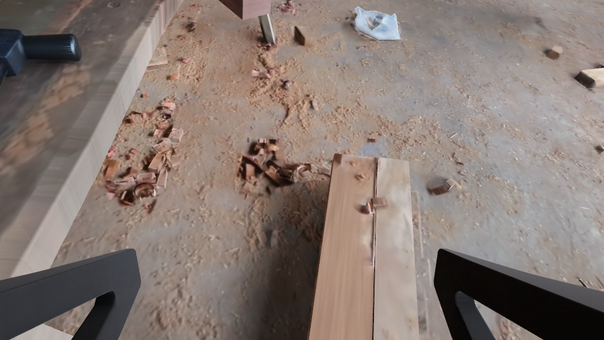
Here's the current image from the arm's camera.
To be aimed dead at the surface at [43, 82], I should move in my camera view up.
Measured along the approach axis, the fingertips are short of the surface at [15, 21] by 29.3 cm.
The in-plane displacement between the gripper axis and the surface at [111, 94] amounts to 17.4 cm to the left and 3.6 cm up.
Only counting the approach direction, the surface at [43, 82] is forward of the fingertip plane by 22.1 cm.
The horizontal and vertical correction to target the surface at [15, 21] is 30.5 cm to the left and 10.7 cm up.
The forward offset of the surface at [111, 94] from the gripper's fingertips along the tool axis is 22.1 cm.
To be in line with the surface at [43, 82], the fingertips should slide 23.5 cm to the left.
